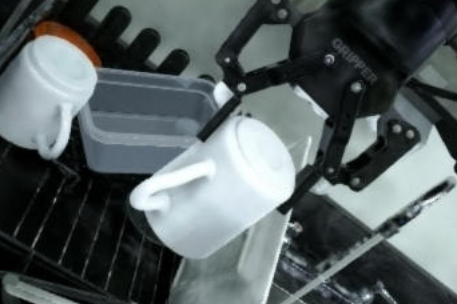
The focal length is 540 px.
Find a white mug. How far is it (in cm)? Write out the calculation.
Pixel: (43, 87)
Edges: (13, 143), (66, 40)
Size in the image = √((66 - 13)² + (143 - 40)²) = 116 px
Actual size ≈ 11.5 cm
Depth = focal length · actual size / size in the image = 540 · 11.5 / 116 = 53.5 cm
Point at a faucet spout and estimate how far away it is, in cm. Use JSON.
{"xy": [388, 231], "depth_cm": 71.2}
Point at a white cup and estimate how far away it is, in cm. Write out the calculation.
Pixel: (237, 194)
Edges: (156, 234), (281, 141)
Size in the image = √((281 - 156)² + (234 - 141)²) = 156 px
Actual size ≈ 10.7 cm
Depth = focal length · actual size / size in the image = 540 · 10.7 / 156 = 37.0 cm
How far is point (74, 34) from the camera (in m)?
0.666
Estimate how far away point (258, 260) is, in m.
0.455
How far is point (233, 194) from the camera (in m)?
0.340
